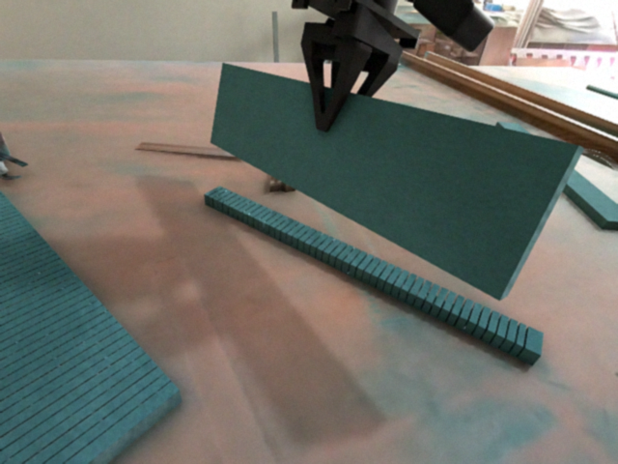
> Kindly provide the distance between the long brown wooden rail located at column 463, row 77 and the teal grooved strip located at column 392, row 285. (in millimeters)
928 mm
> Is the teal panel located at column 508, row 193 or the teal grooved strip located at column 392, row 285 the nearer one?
the teal panel
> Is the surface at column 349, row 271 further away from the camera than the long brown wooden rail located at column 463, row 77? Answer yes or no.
no
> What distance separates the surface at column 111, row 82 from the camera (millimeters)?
840 mm
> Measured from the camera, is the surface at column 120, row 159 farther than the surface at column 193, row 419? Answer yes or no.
yes
